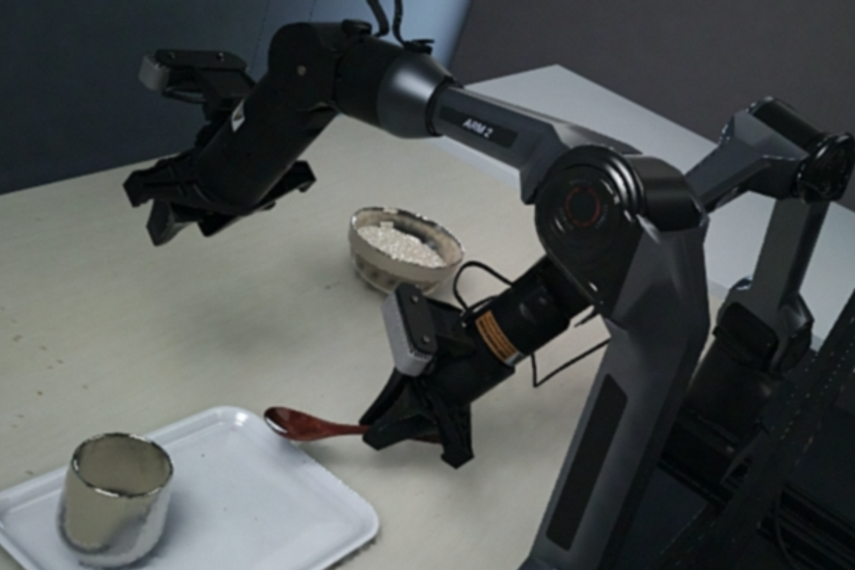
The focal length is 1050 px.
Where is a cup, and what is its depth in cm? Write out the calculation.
Pixel: (108, 499)
Edges: (100, 567), (126, 433)
Size in the image = √((126 - 100)² + (567 - 433)²) = 136 px
Actual size ≈ 9.4 cm
Distance = focal length · actual size / size in the image = 1050 · 9.4 / 136 = 72.6 cm
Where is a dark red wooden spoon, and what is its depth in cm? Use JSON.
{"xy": [287, 417], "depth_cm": 89.7}
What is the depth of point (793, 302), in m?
1.13
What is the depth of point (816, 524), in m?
1.24
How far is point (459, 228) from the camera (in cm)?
150.6
